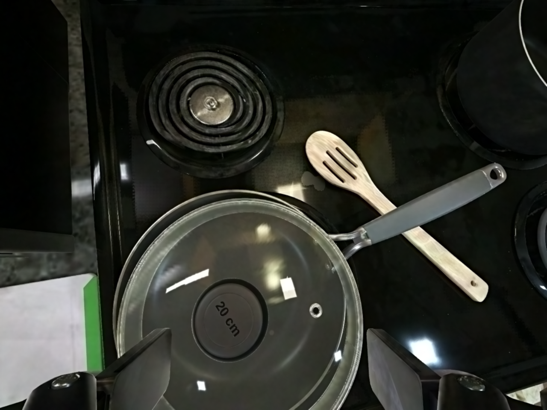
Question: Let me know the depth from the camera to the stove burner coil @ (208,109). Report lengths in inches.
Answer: ~11.9 in

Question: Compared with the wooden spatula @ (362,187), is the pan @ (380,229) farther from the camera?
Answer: No

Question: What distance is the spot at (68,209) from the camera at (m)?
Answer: ~0.302 m

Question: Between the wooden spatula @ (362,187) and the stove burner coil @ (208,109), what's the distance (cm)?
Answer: ~21.4 cm

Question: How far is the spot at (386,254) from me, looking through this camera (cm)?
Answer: ~31.3 cm

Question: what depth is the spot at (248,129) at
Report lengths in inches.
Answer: ~12.0 in

